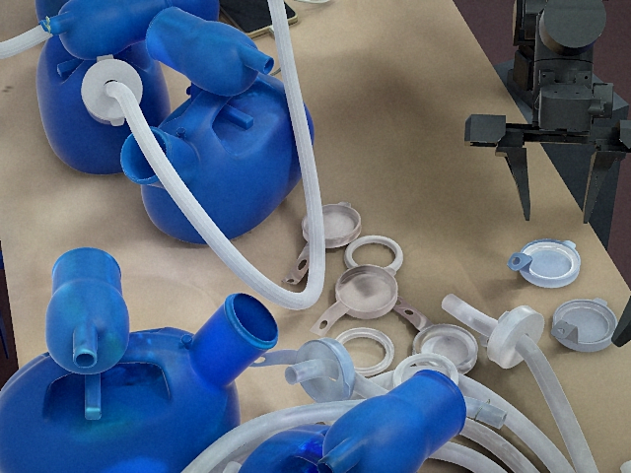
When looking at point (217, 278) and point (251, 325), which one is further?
point (217, 278)

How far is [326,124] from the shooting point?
1.68 meters

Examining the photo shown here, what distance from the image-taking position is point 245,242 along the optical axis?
1531 millimetres

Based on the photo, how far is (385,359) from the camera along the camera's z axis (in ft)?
4.58

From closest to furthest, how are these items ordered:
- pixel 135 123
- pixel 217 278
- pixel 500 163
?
pixel 135 123 → pixel 217 278 → pixel 500 163

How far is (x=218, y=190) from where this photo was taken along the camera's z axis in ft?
4.87

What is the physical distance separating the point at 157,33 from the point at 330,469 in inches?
23.40

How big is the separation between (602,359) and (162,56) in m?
0.53

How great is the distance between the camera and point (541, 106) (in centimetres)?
138.5

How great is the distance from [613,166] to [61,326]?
0.81 m

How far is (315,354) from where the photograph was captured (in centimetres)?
131.4

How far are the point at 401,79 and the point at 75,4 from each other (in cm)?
41.4

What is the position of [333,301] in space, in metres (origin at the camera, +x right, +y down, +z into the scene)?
(0.018, 0.064, 1.465)

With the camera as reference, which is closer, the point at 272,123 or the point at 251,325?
the point at 251,325

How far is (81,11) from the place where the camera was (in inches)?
59.58

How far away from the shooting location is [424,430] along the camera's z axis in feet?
3.59

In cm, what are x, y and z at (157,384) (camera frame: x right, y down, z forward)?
(-13.4, 12.6, 125.9)
